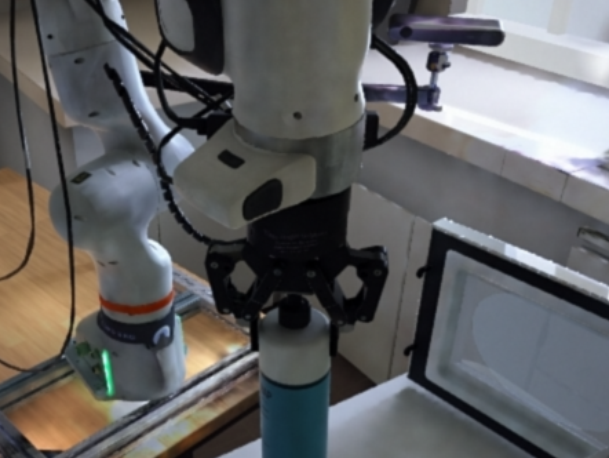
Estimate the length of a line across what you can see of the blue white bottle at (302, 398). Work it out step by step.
True size ~ 6.0 cm
Edges: (260, 398), (328, 398)
Size in the image = 328 - 260 = 68 px
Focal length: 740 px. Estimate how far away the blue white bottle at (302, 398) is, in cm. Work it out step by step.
Depth = focal length * true size / size in the image = 740 * 6.0 / 68 = 65.3 cm
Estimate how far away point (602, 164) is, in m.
1.467
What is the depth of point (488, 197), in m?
1.703
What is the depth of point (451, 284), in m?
1.089
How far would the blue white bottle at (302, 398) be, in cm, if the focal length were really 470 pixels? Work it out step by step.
Depth = focal length * true size / size in the image = 470 * 6.0 / 68 = 41.5 cm
